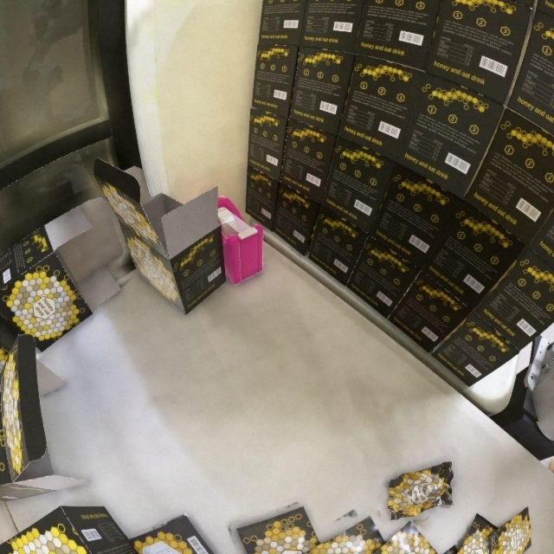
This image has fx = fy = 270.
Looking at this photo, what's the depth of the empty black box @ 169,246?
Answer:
It's 28.2 centimeters away.
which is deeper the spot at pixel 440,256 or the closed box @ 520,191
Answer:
The spot at pixel 440,256 is more distant.
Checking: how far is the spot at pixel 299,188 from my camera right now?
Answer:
The spot at pixel 299,188 sits about 40.9 centimeters away.
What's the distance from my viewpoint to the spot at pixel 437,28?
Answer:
About 15.0 centimeters.
